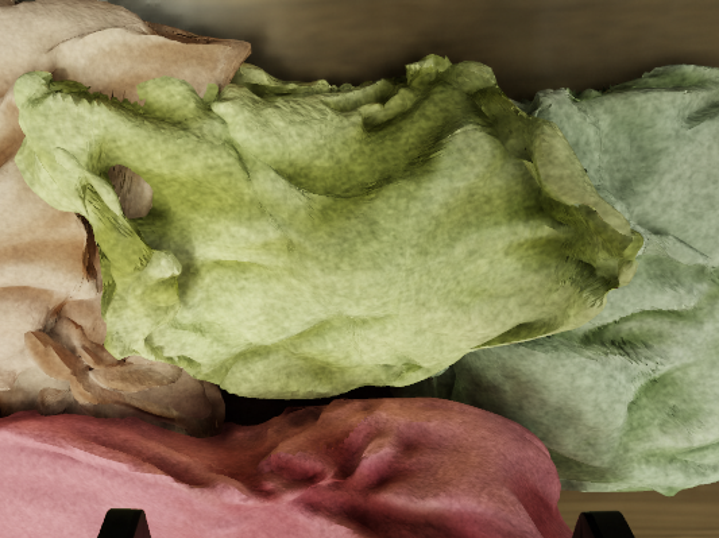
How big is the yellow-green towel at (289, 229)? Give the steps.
True span ≈ 15.6 cm
Opposite edges: (94, 237), (624, 216)
Apparent span = √((624 - 94)² + (237 - 216)²) = 530 px
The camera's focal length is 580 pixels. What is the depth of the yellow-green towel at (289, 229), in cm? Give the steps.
Depth = focal length × true span / apparent span = 580 × 15.6 / 530 = 17.1 cm
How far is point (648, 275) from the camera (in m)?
0.216
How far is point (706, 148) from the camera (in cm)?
19.6
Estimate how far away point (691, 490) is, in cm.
29.8
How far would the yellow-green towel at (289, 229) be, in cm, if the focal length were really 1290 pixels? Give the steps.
Depth = focal length × true span / apparent span = 1290 × 15.6 / 530 = 38.0 cm
